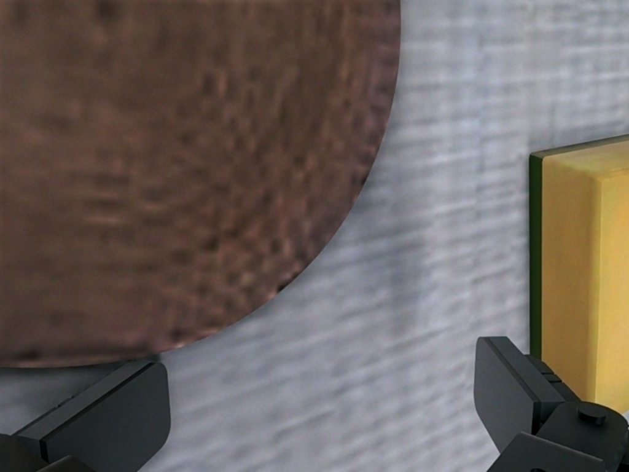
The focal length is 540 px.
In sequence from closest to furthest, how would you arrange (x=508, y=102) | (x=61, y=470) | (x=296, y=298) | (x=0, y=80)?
(x=61, y=470)
(x=0, y=80)
(x=296, y=298)
(x=508, y=102)

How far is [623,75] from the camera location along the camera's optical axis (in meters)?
0.204

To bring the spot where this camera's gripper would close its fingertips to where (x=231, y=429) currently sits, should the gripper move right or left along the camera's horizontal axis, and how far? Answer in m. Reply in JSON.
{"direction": "left", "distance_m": 0.024}

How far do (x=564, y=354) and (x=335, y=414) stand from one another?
86 millimetres

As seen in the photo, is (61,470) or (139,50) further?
(139,50)

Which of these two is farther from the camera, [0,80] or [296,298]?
[296,298]

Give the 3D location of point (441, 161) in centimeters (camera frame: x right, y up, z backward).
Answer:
(4.0, 2.3, -16.9)

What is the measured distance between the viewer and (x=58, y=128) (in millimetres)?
110

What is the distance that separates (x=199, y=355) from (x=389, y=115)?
0.281ft

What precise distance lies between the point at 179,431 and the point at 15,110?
8.8cm

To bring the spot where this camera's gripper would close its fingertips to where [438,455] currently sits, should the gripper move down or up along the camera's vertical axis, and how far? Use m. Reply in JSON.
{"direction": "down", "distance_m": 0.043}

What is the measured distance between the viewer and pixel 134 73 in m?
0.115

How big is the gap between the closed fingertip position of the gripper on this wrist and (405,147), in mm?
68

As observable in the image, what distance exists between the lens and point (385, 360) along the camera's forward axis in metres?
0.172

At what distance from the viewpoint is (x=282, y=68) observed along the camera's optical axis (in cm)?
13.1

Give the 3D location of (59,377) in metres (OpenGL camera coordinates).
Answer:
(-0.059, -0.033, -0.125)

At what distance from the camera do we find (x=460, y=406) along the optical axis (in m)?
0.193

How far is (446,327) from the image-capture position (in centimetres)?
18.3

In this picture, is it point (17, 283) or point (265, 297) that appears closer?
point (17, 283)

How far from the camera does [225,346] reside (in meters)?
0.144

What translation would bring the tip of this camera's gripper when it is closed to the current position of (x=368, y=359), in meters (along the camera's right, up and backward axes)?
(0.016, -0.003, -0.018)

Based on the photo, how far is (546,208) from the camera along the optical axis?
18.4cm

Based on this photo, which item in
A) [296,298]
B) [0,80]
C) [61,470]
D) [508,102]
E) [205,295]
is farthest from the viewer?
[508,102]

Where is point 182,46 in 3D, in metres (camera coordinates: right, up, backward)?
(-0.029, 0.042, -0.119)

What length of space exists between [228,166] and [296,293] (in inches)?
1.69

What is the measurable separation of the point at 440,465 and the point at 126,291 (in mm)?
133

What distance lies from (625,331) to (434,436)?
0.244 feet
